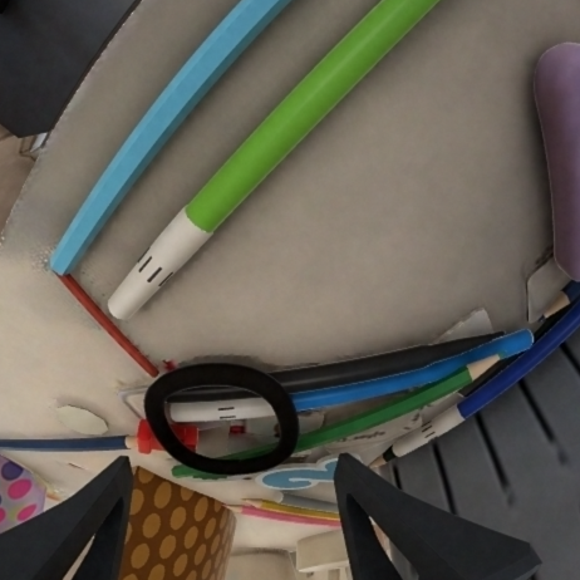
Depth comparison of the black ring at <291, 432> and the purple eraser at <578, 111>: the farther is the black ring.
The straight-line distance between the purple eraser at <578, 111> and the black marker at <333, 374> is 0.111 m.
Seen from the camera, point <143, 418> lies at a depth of 0.140 m.
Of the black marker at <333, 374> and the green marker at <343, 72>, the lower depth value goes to the green marker.
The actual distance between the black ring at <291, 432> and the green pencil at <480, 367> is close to 0.075 m.
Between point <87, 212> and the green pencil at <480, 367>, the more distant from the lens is the green pencil at <480, 367>.
